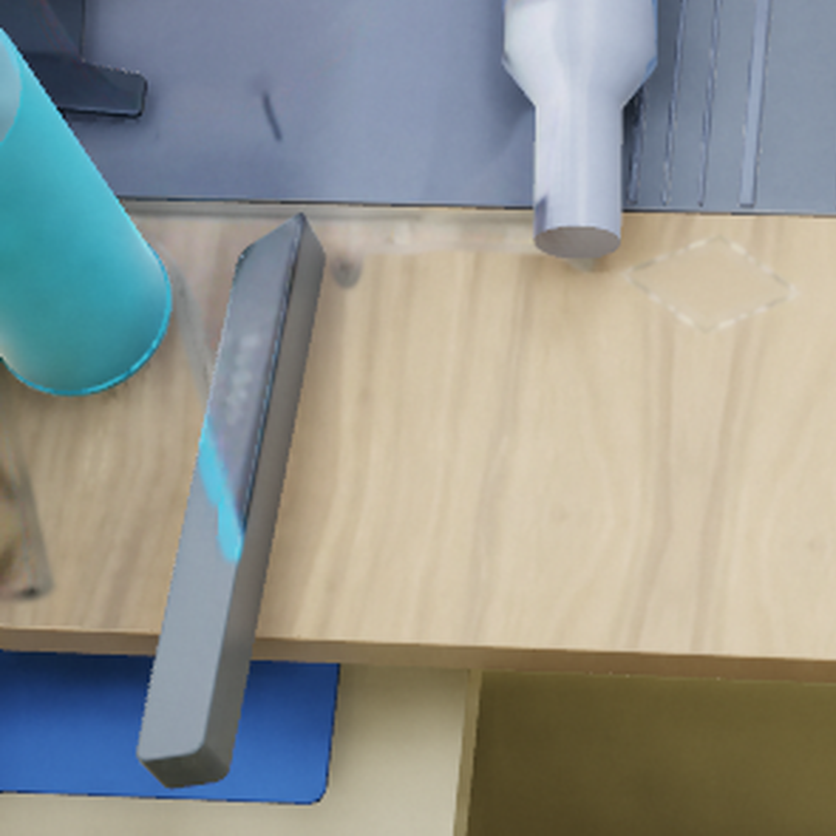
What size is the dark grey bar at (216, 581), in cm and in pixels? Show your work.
True size ≈ 13.1 cm
Edges: (178, 787), (285, 221)
Size in pixels = sqrt((285 - 178)^2 + (787 - 221)^2) = 576 px
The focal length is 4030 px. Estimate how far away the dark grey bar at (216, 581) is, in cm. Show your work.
Distance from the camera = focal length * true size / size in pixels = 4030 * 13.1 / 576 = 91.7 cm
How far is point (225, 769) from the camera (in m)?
0.90
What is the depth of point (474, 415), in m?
0.93
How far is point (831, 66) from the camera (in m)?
0.95
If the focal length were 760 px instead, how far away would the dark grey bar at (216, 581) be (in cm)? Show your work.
Distance from the camera = focal length * true size / size in pixels = 760 * 13.1 / 576 = 17.3 cm
